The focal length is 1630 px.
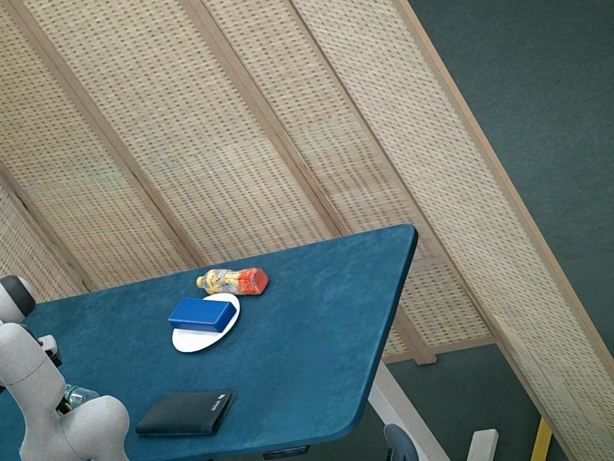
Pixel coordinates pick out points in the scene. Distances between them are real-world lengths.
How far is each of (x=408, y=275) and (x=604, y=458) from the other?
0.898 metres

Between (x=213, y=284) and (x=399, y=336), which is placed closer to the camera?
(x=213, y=284)

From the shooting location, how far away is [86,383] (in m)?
4.365

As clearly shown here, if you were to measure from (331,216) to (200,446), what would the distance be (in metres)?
0.961

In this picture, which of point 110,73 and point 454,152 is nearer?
point 454,152

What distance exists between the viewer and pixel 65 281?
512.5 cm

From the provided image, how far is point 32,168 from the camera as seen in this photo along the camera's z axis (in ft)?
16.036

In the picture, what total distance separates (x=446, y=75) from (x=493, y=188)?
324mm

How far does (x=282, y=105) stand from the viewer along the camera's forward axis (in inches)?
172.88

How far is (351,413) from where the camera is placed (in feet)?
12.179

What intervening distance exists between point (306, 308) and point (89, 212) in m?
1.082

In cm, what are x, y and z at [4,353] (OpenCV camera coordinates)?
(-63.8, 26.0, 343.4)

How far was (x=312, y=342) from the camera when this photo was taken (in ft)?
13.088

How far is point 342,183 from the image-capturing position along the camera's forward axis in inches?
178.14

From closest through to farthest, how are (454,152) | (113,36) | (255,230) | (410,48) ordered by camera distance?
(410,48) → (454,152) → (113,36) → (255,230)

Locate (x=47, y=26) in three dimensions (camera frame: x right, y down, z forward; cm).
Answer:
(-70.5, -55.2, 441.7)

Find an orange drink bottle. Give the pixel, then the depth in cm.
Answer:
(243,280), 424.4 cm

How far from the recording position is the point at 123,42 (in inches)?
172.72
